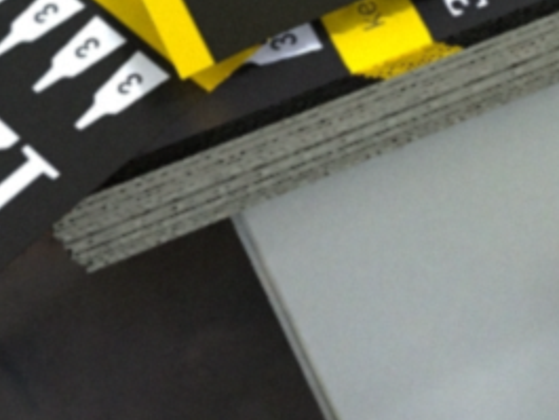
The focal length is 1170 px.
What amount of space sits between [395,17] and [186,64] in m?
0.05

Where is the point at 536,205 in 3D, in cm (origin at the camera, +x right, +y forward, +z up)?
(6.3, 28.1, 0.1)

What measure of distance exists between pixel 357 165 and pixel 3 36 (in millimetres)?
88

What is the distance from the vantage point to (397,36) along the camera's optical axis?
25.8 cm

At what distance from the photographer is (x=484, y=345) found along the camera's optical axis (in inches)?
10.45

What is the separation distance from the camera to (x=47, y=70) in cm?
26.0

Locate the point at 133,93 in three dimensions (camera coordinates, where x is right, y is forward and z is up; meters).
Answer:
(-0.031, 0.256, 0.025)

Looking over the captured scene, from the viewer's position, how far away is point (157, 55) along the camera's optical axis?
260mm

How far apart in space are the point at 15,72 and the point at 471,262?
112mm

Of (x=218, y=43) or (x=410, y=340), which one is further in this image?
(x=410, y=340)

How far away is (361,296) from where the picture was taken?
27.4cm

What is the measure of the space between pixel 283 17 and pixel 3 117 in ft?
0.21

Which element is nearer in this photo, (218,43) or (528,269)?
(218,43)

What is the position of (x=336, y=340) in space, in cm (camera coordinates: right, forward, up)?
(1.3, 26.9, -3.0)

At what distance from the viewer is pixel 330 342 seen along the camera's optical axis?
269mm

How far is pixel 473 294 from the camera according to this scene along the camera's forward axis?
272 mm

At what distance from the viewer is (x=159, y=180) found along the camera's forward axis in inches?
10.24

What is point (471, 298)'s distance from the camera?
27.1 centimetres

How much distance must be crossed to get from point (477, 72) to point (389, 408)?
0.269ft
